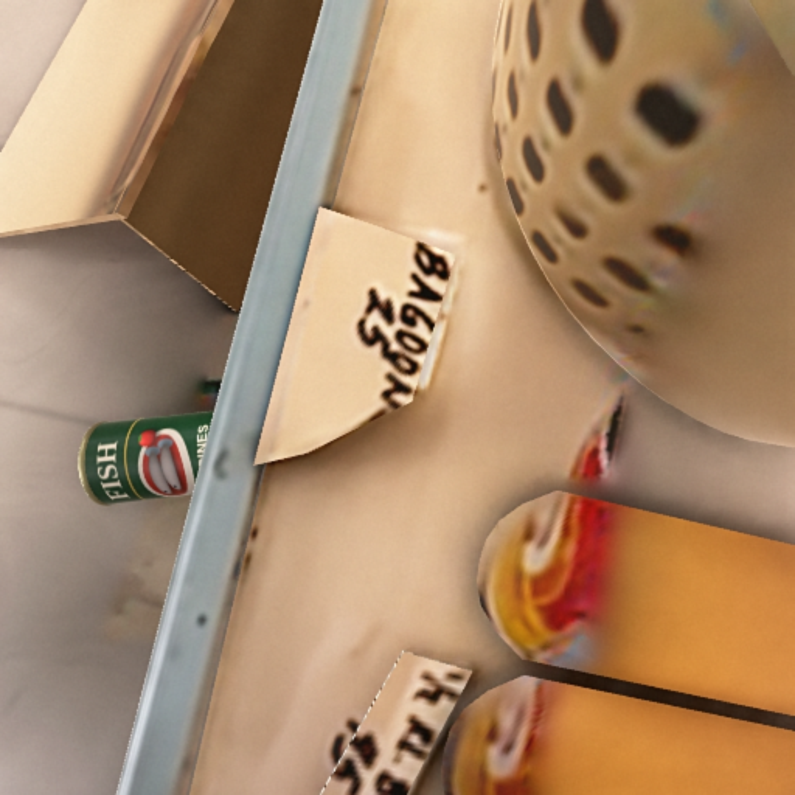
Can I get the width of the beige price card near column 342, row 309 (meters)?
around 0.045 meters
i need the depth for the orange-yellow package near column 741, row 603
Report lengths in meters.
around 0.134 meters
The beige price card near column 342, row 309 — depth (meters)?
around 0.145 meters
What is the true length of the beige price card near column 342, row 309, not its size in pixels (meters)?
around 0.073 meters
